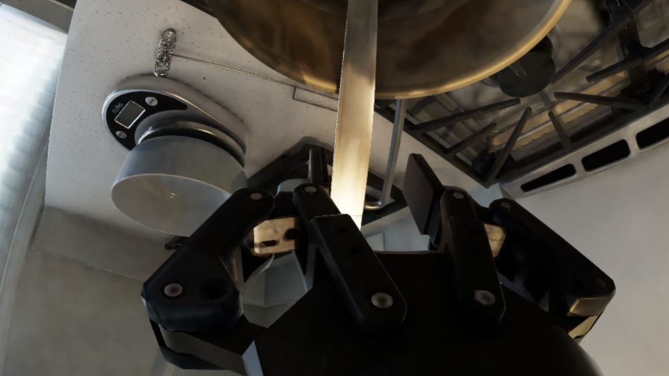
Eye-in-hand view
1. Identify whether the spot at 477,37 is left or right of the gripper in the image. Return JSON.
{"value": "right"}
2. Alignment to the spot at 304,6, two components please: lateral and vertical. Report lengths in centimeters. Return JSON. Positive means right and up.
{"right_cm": -2.8, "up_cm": 7.3}
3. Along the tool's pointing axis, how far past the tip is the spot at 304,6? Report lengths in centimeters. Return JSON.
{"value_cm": 8.7}
